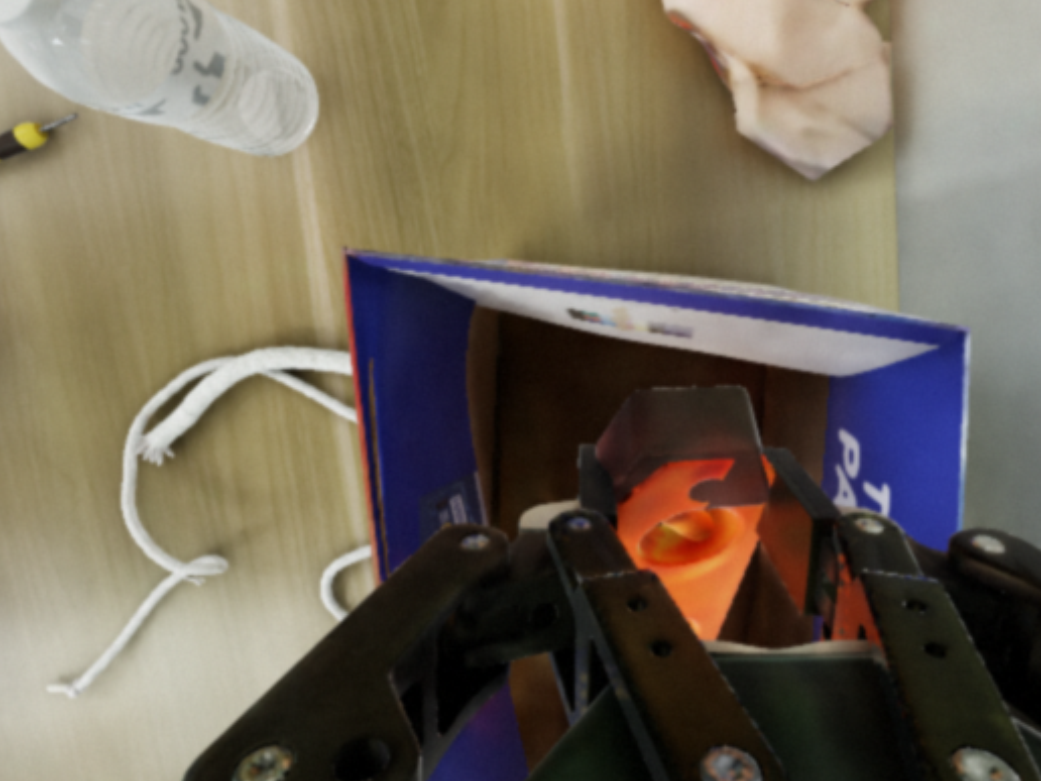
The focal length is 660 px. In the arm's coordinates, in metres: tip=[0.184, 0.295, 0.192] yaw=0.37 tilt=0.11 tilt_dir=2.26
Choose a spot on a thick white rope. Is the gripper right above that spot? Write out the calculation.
Thick white rope: pixel (279, 360)
Going straight down, the gripper lands at: (626, 347)
Error right in the picture ≈ -0.205 m
Error up in the picture ≈ -0.009 m
Picture right, in the arm's axes = (cos(yaw), sin(yaw)) = (cos(0.37), sin(0.37)) = (0.932, 0.362)
Picture up, in the arm's axes = (-sin(yaw), cos(yaw)) = (-0.362, 0.932)
Move = error right × picture right + error up × picture up = -0.205 × (0.932, 0.362) + (-0.009) × (-0.362, 0.932) = (-0.188, -0.083) m
Goal = tip + move = (0.184, 0.295) + (-0.188, -0.083) = (-0.004, 0.212) m
Distance to move = √((-0.188)² + (-0.083)²) = 0.206 m
Lined up (within 0.02 m)? 0.206 ≥ 0.02, so no
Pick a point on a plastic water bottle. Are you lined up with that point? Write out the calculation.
Plastic water bottle: pixel (176, 35)
Going straight down, the gripper lands at: (626, 347)
Error right in the picture ≈ -0.181 m
Error up in the picture ≈ 0.136 m
Picture right, in the arm's axes = (cos(yaw), sin(yaw)) = (cos(0.37), sin(0.37)) = (0.932, 0.362)
Picture up, in the arm's axes = (-sin(yaw), cos(yaw)) = (-0.362, 0.932)
Move = error right × picture right + error up × picture up = -0.181 × (0.932, 0.362) + 0.136 × (-0.362, 0.932) = (-0.218, 0.061) m
Goal = tip + move = (0.184, 0.295) + (-0.218, 0.061) = (-0.034, 0.356) m
Distance to move = √((-0.218)² + 0.061²) = 0.226 m
Lined up (within 0.02 m)? 0.226 ≥ 0.02, so no
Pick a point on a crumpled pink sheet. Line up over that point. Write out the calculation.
Crumpled pink sheet: pixel (810, 55)
Going straight down, the gripper lands at: (626, 347)
Error right in the picture ≈ 0.090 m
Error up in the picture ≈ 0.161 m
Picture right, in the arm's axes = (cos(yaw), sin(yaw)) = (cos(0.37), sin(0.37)) = (0.932, 0.362)
Picture up, in the arm's axes = (-sin(yaw), cos(yaw)) = (-0.362, 0.932)
Move = error right × picture right + error up × picture up = 0.090 × (0.932, 0.362) + 0.161 × (-0.362, 0.932) = (0.026, 0.183) m
Goal = tip + move = (0.184, 0.295) + (0.026, 0.183) = (0.210, 0.478) m
Distance to move = √(0.026² + 0.183²) = 0.185 m
Lined up before the move (within 0.02 m)? 0.185 ≥ 0.02, so no
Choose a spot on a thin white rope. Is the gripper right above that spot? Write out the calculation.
Thin white rope: pixel (204, 566)
Going straight down, the gripper lands at: (626, 347)
Error right in the picture ≈ -0.246 m
Error up in the picture ≈ -0.130 m
Picture right, in the arm's axes = (cos(yaw), sin(yaw)) = (cos(0.37), sin(0.37)) = (0.932, 0.362)
Picture up, in the arm's axes = (-sin(yaw), cos(yaw)) = (-0.362, 0.932)
Move = error right × picture right + error up × picture up = -0.246 × (0.932, 0.362) + (-0.130) × (-0.362, 0.932) = (-0.182, -0.210) m
Goal = tip + move = (0.184, 0.295) + (-0.182, -0.210) = (0.002, 0.085) m
Distance to move = √((-0.182)² + (-0.210)²) = 0.278 m
Lined up (within 0.02 m)? 0.278 ≥ 0.02, so no
